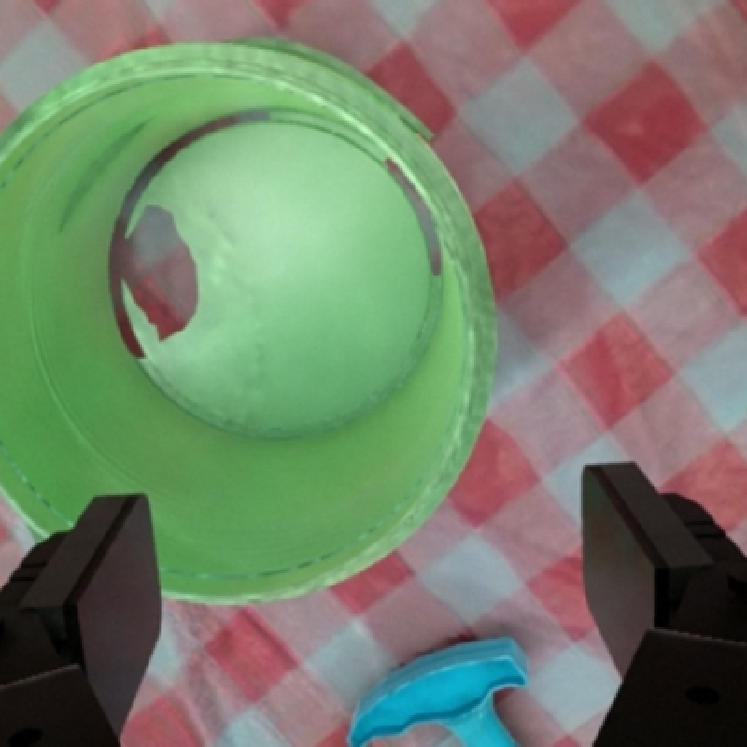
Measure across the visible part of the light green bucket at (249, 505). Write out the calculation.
Actual size ≈ 14.5 cm
Edge pixels: (160, 45), (271, 600)
Apparent size = √((271 − 160)² + (600 − 45)²) = 566 px
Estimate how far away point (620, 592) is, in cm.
13.0
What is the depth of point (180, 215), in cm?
37.5
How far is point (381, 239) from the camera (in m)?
0.373
